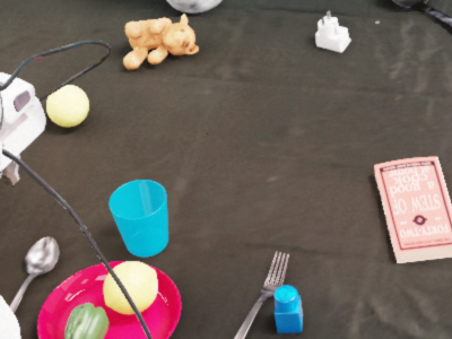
If you measured from the camera, would the red book or the orange toy bear seen at (180, 33) be closer? Answer in a sentence.

The red book is in front.

Teleop here, how wide is the blue cup so I can set the jaws? Answer in a sentence.

It measures about 0.07 m.

Compared to 0.07 m, is the red book wider? Answer yes or no.

Yes.

what is distance of the blue cup to the camera
Tell me briefly.

1.86 m from the camera.

How long is the blue cup, as best you can tell? Tell me briefly.

Approximately 0.10 m.

how far away is the silver spoon from the camera in this shot
Tell me briefly.

1.86 m or so.

